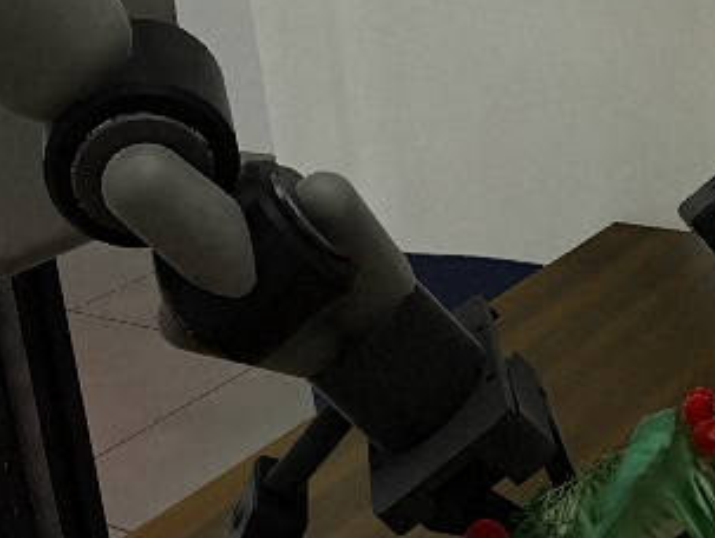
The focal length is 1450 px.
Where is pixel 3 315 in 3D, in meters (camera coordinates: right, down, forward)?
(-0.224, 0.028, 0.954)

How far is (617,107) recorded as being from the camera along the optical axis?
3.520ft

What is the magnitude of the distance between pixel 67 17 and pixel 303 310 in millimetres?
125

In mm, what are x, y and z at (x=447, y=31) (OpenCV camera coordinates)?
(71, -190, 1155)

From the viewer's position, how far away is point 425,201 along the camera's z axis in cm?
122.2

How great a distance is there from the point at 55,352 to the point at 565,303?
1.111 feet

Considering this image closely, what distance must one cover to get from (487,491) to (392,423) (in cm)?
7.7

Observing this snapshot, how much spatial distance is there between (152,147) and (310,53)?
79.9cm

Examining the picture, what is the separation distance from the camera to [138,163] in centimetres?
47.0

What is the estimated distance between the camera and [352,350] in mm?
543

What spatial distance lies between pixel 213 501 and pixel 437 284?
50.2 centimetres

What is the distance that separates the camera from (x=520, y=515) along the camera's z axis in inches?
23.52

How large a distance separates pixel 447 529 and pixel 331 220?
0.490 ft

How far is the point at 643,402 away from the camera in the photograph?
814mm

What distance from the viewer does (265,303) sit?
0.49m

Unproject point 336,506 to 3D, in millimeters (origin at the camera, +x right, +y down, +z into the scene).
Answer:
(-10, 120, 753)

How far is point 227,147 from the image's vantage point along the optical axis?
48.9 cm

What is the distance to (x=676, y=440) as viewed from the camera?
61.8 cm
